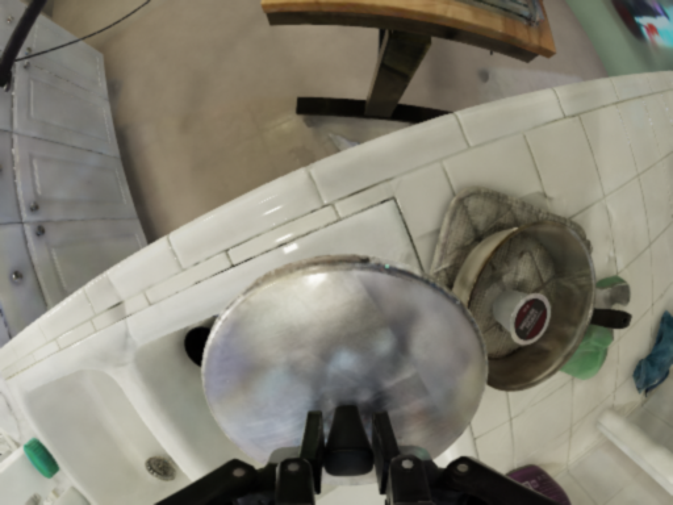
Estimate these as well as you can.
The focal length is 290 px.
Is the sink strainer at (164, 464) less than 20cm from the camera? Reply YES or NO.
NO
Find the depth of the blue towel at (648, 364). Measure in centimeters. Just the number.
27.7
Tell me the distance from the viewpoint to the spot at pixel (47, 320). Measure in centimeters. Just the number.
27.2
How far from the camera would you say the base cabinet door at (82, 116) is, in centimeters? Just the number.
78.7
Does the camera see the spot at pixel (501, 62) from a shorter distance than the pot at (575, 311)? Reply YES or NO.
NO
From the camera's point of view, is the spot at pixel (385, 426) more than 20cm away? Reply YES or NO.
NO
